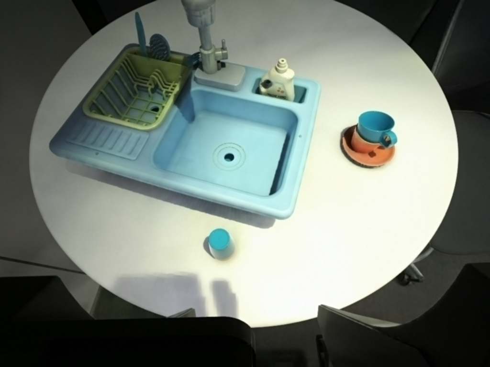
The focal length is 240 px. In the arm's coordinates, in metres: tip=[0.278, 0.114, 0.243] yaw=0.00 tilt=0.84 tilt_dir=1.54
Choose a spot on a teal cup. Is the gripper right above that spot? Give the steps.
Teal cup: pixel (227, 245)
Going straight down, the gripper lands at: (250, 305)
Error right in the image ≈ -0.031 m
Error up in the image ≈ 0.076 m
Image right, in the arm's axes = (cos(yaw), sin(yaw)) = (cos(0.00), sin(0.00)) = (1.000, 0.000)
Image up, in the arm's axes = (-sin(yaw), cos(yaw)) = (0.000, 1.000)
Move = error right × image right + error up × image up = -0.031 × (1.000, 0.000) + 0.076 × (0.000, 1.000) = (-0.031, 0.076) m
Target = tip + move = (0.278, 0.114) + (-0.031, 0.076) = (0.247, 0.190) m
Length of the move = √((-0.031)² + 0.076²) = 0.082 m
Lined up (within 0.02 m)? 0.082 ≥ 0.02, so no
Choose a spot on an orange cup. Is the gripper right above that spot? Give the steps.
Orange cup: pixel (365, 145)
Going straight down, the gripper lands at: (250, 305)
Error right in the image ≈ 0.219 m
Error up in the image ≈ 0.257 m
Image right, in the arm's axes = (cos(yaw), sin(yaw)) = (cos(0.00), sin(0.00)) = (1.000, 0.000)
Image up, in the arm's axes = (-sin(yaw), cos(yaw)) = (0.000, 1.000)
Move = error right × image right + error up × image up = 0.219 × (1.000, 0.000) + 0.257 × (0.000, 1.000) = (0.219, 0.257) m
Target = tip + move = (0.278, 0.114) + (0.219, 0.257) = (0.497, 0.371) m
Length of the move = √(0.219² + 0.257²) = 0.338 m
Lined up (within 0.02 m)? 0.338 ≥ 0.02, so no
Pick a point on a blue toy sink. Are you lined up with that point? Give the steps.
Blue toy sink: pixel (194, 144)
Going straight down, the gripper lands at: (250, 305)
Error right in the image ≈ -0.093 m
Error up in the image ≈ 0.269 m
Image right, in the arm's axes = (cos(yaw), sin(yaw)) = (cos(0.00), sin(0.00)) = (1.000, 0.000)
Image up, in the arm's axes = (-sin(yaw), cos(yaw)) = (0.000, 1.000)
Move = error right × image right + error up × image up = -0.093 × (1.000, 0.000) + 0.269 × (0.000, 1.000) = (-0.093, 0.269) m
Target = tip + move = (0.278, 0.114) + (-0.093, 0.269) = (0.185, 0.383) m
Length of the move = √((-0.093)² + 0.269²) = 0.285 m
Lined up (within 0.02 m)? 0.285 ≥ 0.02, so no
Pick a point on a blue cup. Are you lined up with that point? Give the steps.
Blue cup: pixel (377, 121)
Going straight down, the gripper lands at: (250, 305)
Error right in the image ≈ 0.248 m
Error up in the image ≈ 0.301 m
Image right, in the arm's axes = (cos(yaw), sin(yaw)) = (cos(0.00), sin(0.00)) = (1.000, 0.000)
Image up, in the arm's axes = (-sin(yaw), cos(yaw)) = (0.000, 1.000)
Move = error right × image right + error up × image up = 0.248 × (1.000, 0.000) + 0.301 × (0.000, 1.000) = (0.248, 0.301) m
Target = tip + move = (0.278, 0.114) + (0.248, 0.301) = (0.526, 0.415) m
Length of the move = √(0.248² + 0.301²) = 0.390 m
Lined up (within 0.02 m)? 0.390 ≥ 0.02, so no
